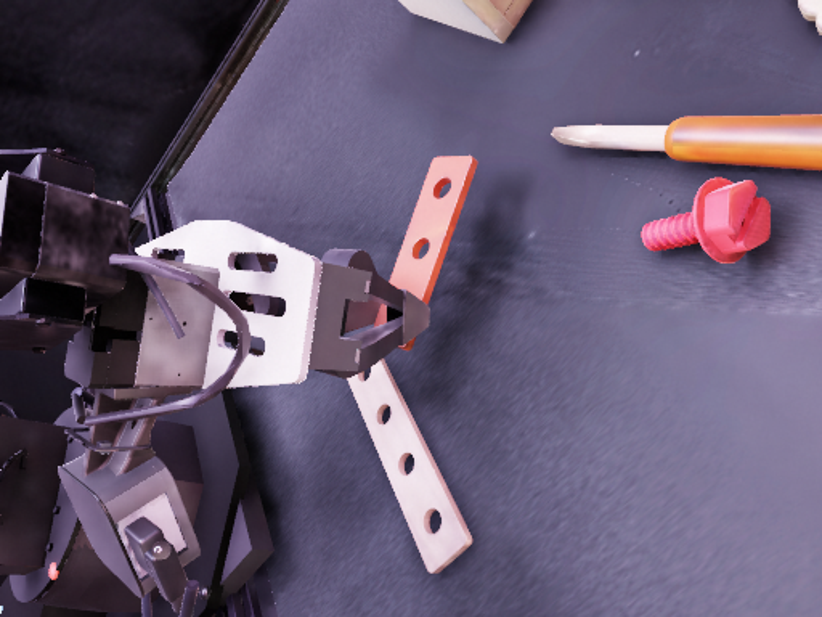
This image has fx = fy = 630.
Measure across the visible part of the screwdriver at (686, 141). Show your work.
True span ≈ 1.9 cm
Opposite edges: (686, 117), (686, 162)
Span in the image = 162 − 117 = 45 px
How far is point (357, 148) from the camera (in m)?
0.493
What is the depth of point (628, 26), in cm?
34.0
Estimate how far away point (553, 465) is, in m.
0.290
